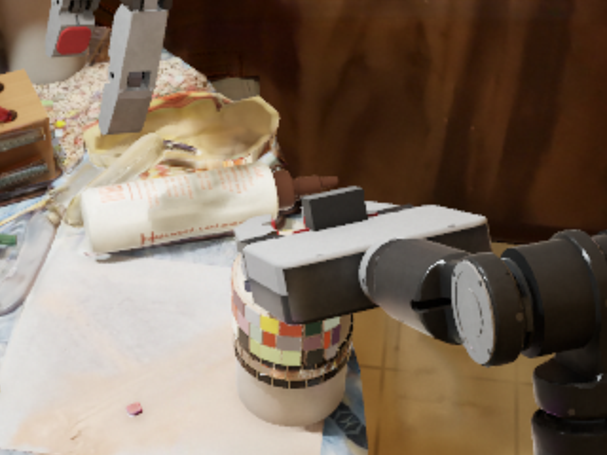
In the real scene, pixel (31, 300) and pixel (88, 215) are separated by 0.1 m, point to point.
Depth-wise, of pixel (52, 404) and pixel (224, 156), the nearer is pixel (52, 404).
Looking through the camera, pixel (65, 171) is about 1.4 m away.
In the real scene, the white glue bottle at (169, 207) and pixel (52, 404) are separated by 0.2 m, point to point.
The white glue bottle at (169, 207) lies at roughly 1.3 m from the camera.
